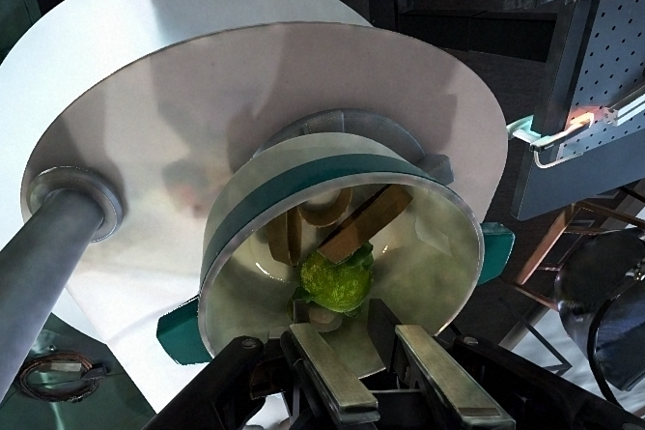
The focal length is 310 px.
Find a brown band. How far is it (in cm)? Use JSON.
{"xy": [344, 243], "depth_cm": 15.7}
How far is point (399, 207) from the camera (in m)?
0.145
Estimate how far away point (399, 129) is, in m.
0.165
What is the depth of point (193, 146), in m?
0.160
